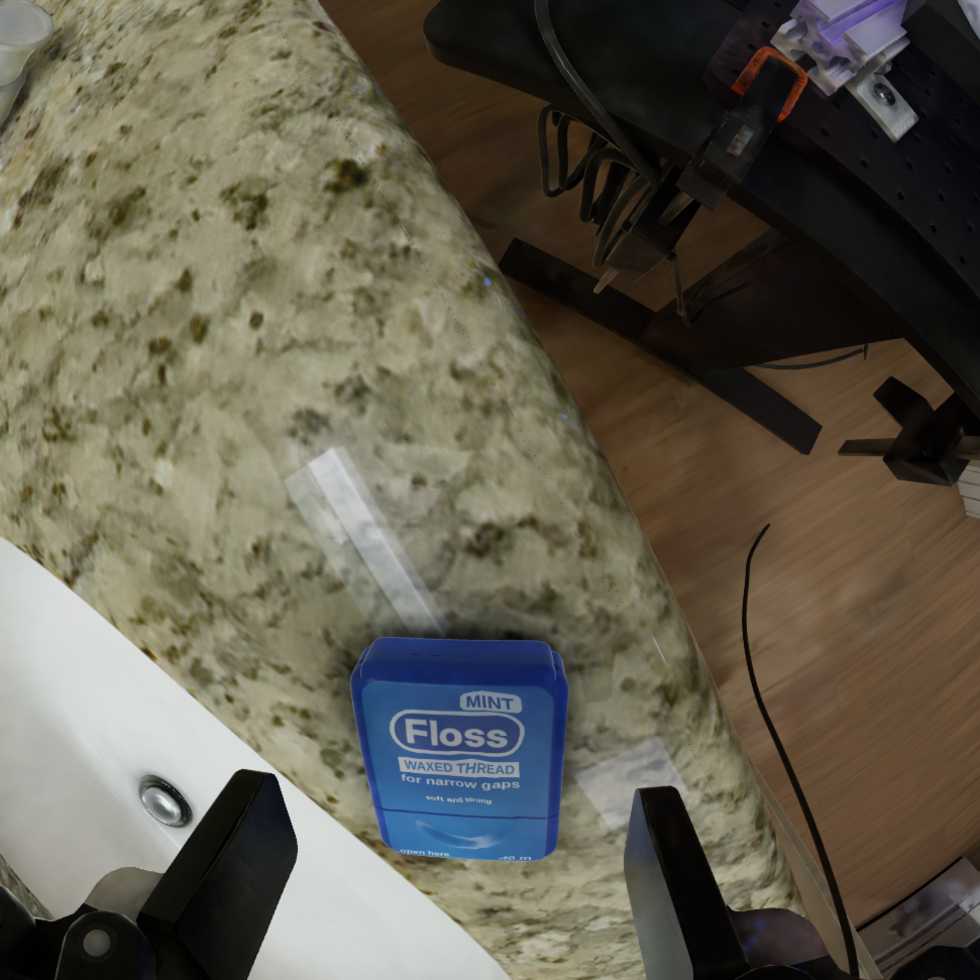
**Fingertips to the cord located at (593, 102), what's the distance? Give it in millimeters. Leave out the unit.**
254

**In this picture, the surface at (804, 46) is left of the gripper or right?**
right

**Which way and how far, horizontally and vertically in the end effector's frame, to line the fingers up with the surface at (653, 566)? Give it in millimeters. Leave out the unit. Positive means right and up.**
39, 37

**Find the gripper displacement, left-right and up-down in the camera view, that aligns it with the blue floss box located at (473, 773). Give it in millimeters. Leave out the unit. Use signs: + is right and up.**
3, 3

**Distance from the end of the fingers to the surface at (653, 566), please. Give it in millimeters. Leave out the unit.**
62

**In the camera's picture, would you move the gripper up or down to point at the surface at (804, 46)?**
up

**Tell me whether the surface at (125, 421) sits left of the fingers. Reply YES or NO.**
YES

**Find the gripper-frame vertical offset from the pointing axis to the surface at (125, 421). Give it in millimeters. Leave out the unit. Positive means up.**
70

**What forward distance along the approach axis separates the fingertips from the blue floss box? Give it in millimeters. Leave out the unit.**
7

